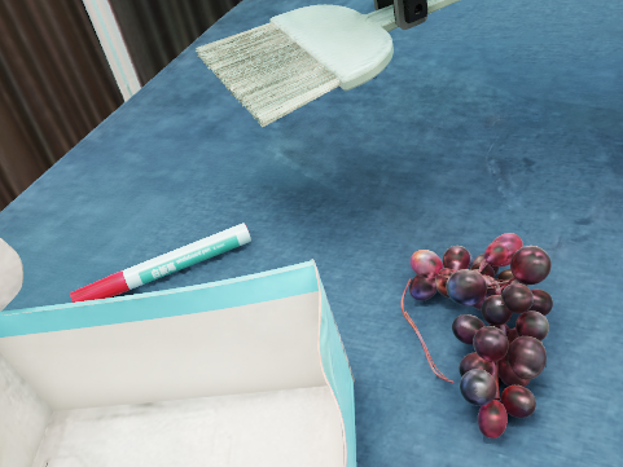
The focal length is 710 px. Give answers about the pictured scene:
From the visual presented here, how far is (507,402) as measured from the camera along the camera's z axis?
15.06 inches

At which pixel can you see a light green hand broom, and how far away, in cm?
(308, 64), 45.3 cm

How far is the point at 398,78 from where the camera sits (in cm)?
70.6

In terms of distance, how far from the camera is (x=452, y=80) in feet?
2.237

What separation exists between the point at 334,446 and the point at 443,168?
0.876 feet

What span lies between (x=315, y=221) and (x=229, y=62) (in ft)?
0.481

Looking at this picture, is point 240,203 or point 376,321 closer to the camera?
point 376,321

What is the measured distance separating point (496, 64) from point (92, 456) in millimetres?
506

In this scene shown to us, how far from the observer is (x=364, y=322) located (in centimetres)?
46.8

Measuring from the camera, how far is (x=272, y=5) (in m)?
0.916

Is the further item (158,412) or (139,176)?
(139,176)

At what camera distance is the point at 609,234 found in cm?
48.5

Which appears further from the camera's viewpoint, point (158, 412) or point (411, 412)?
point (158, 412)

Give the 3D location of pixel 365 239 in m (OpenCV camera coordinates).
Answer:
(0.041, 0.005, 0.530)

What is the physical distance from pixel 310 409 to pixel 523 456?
12.1 cm

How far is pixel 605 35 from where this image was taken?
0.690 meters

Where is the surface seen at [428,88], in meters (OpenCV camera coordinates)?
(0.112, -0.139, 0.680)

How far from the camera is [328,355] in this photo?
32.5 cm
